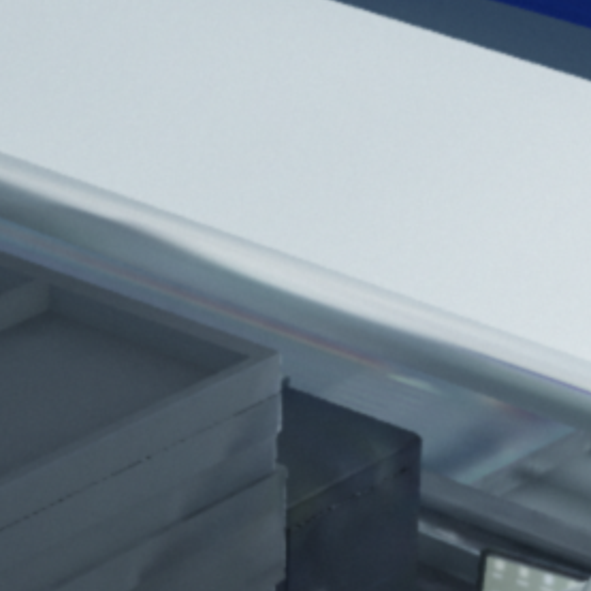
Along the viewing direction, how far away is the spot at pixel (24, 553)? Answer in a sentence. Its depth is about 2.92 m.
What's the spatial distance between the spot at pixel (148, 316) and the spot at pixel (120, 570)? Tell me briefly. Close to 0.22 m.
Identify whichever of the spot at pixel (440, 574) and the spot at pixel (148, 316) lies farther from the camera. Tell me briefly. The spot at pixel (440, 574).
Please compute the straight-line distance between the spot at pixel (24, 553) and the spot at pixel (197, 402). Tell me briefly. About 0.18 m apart.
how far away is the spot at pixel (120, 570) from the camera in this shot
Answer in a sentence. The spot at pixel (120, 570) sits about 3.00 m away.
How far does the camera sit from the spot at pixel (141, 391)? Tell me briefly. Roughly 3.07 m from the viewpoint.
